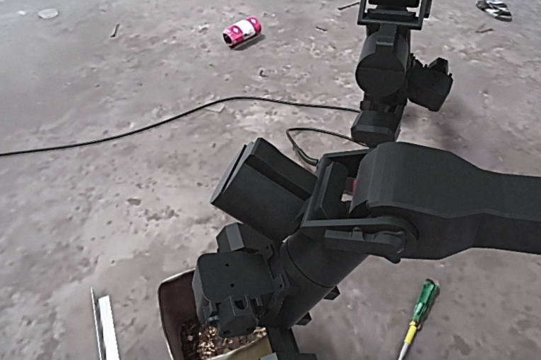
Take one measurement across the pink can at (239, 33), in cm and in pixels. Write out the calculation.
Physical span ≈ 11.8 cm
Opposite edges: (224, 41), (260, 23)
Span in pixels = √((260 − 224)² + (41 − 23)²) = 40 px
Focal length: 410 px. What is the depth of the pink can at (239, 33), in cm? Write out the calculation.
Depth = focal length × physical span ÷ span in pixels = 410 × 11.8 ÷ 40 = 121.0 cm
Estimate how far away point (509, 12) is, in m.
1.219
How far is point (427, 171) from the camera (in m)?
0.262
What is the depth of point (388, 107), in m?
0.592
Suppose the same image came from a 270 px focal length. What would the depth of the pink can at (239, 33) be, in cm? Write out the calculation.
Depth = focal length × physical span ÷ span in pixels = 270 × 11.8 ÷ 40 = 79.7 cm
